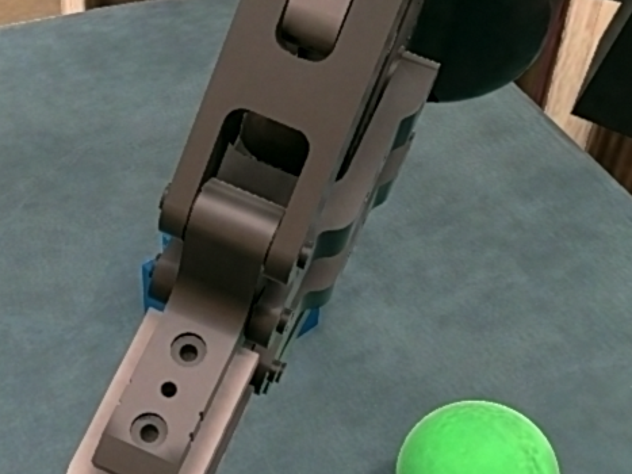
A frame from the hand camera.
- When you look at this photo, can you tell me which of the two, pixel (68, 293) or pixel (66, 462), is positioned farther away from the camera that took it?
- Pixel (68, 293).
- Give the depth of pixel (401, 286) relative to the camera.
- 59 cm.
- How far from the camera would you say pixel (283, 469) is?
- 49 cm.
